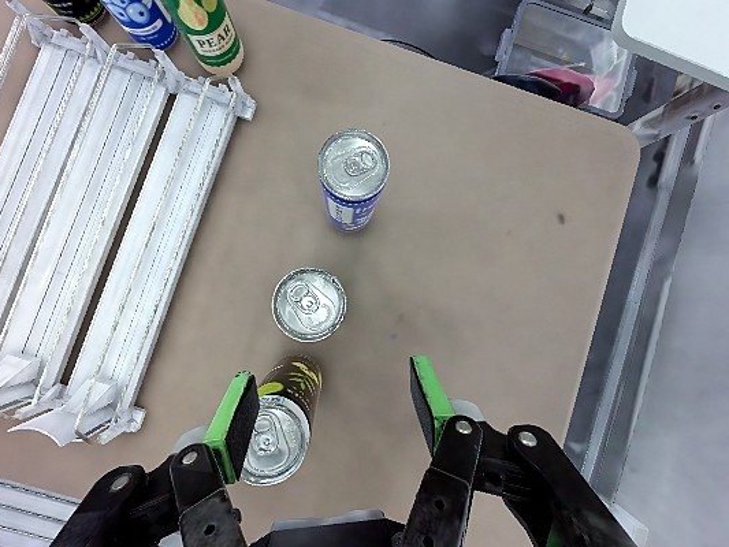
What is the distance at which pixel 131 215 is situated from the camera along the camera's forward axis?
30.7cm

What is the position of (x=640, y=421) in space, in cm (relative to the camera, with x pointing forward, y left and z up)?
(120.0, -109.5, -59.1)

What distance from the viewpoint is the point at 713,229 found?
116.2cm

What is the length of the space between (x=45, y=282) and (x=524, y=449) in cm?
44.0

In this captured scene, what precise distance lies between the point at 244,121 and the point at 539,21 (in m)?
1.523

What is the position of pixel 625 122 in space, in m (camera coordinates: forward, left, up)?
(1.366, -1.181, 0.689)

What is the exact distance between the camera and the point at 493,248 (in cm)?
35.1

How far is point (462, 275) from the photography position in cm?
34.7

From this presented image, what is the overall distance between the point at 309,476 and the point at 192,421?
0.143m

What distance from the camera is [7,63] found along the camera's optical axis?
0.770 ft

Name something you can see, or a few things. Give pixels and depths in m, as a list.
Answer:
- blue can [361,185]: 0.210 m
- white can rack [34,204]: 0.299 m

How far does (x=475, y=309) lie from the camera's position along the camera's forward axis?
34.6cm

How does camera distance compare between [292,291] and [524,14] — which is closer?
[292,291]

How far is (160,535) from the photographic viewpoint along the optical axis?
0.292ft

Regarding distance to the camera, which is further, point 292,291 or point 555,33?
point 555,33

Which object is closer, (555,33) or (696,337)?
(696,337)

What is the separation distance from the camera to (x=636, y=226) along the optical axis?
135.2 centimetres

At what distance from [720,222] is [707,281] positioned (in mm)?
233
